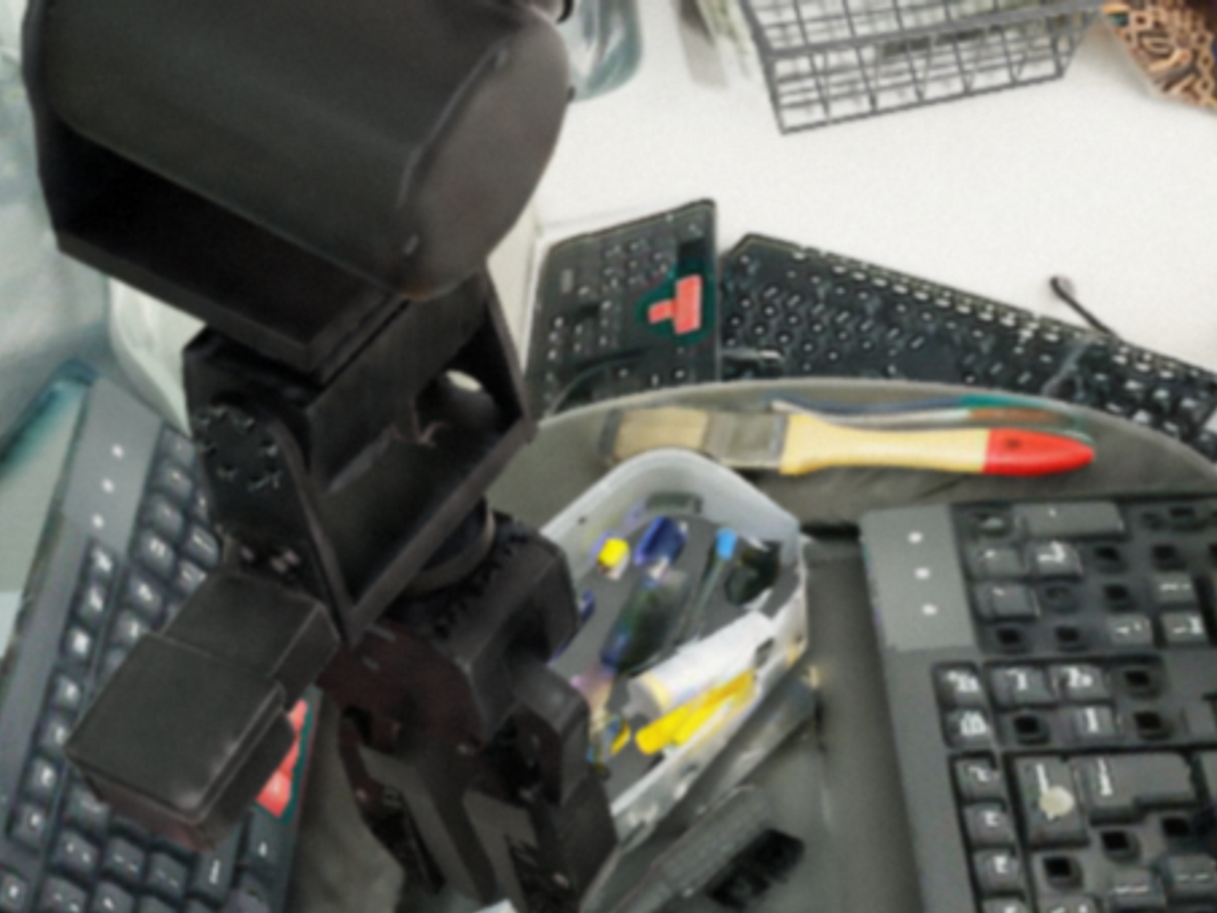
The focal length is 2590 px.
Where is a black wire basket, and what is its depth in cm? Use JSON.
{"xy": [997, 17], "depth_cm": 173.0}
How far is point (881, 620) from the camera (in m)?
0.949
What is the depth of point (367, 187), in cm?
60.6
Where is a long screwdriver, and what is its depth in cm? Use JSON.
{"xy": [747, 809], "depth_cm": 90.2}
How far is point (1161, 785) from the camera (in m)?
0.862
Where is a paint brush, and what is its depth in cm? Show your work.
Location: (768, 445)
Edges: (617, 434), (1095, 460)
Size in the image = sqrt((1095 - 617)^2 + (460 - 434)^2) = 479 px
Actual size: about 18.9 cm
Depth = focal length * actual size / size in the image = 2590 * 18.9 / 479 = 102.2 cm
